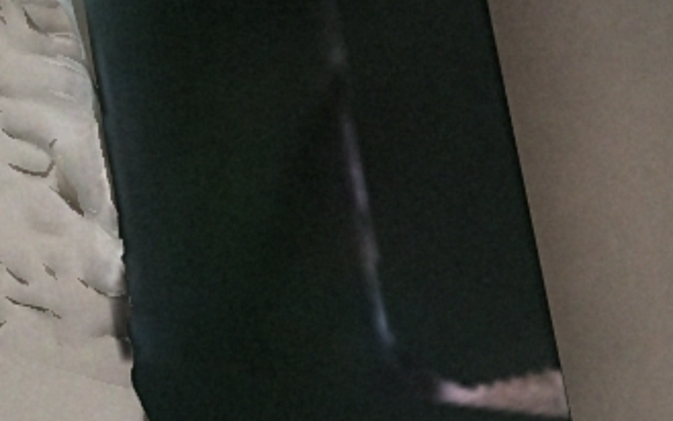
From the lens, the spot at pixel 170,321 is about 1.61 metres away.
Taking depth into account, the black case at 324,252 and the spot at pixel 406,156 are 0.07 metres apart.
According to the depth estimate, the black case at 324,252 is 1.61 metres from the camera.
